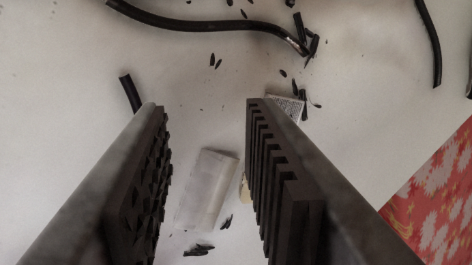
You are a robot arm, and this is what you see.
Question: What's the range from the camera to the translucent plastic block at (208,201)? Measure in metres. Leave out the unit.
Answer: 0.140

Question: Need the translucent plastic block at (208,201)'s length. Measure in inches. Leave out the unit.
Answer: 1.9

